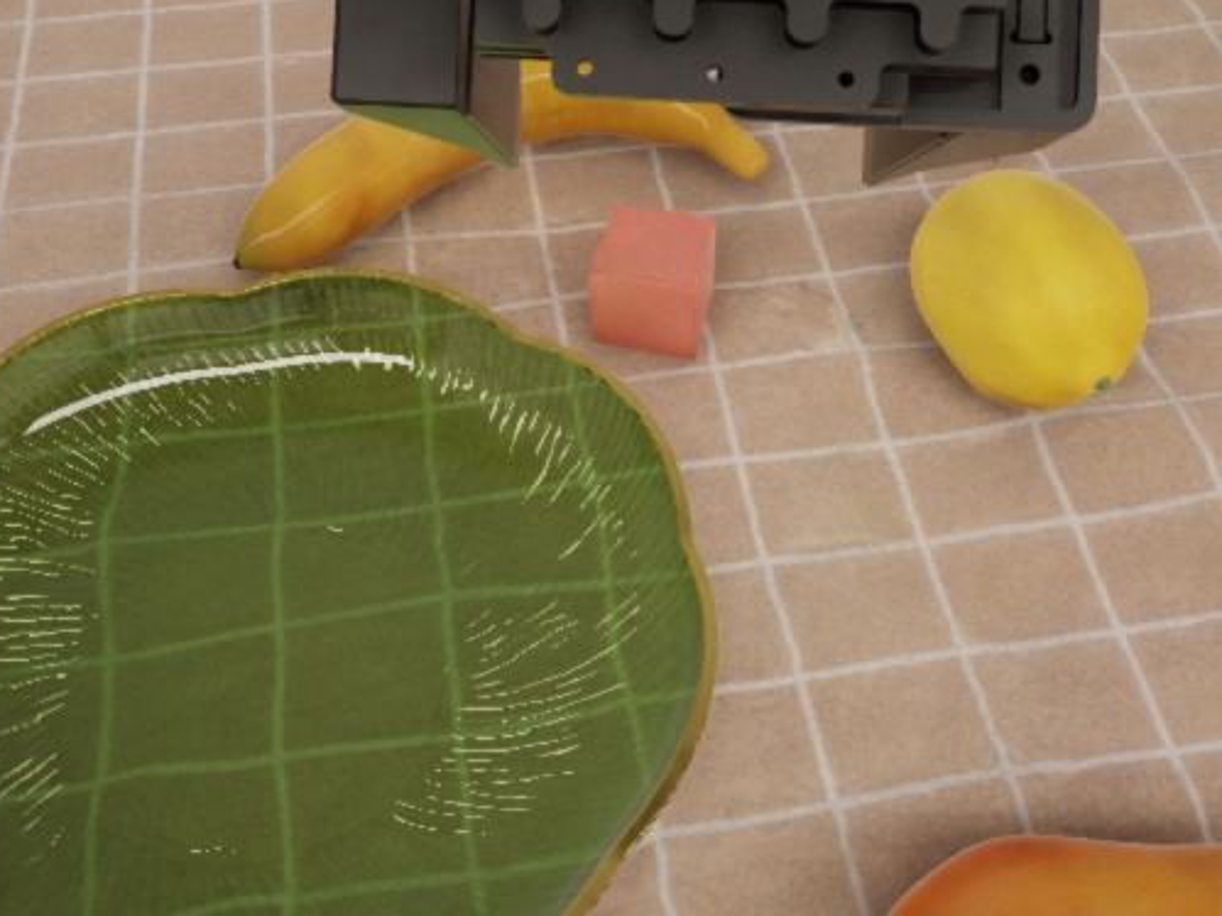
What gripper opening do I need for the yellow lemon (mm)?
64mm
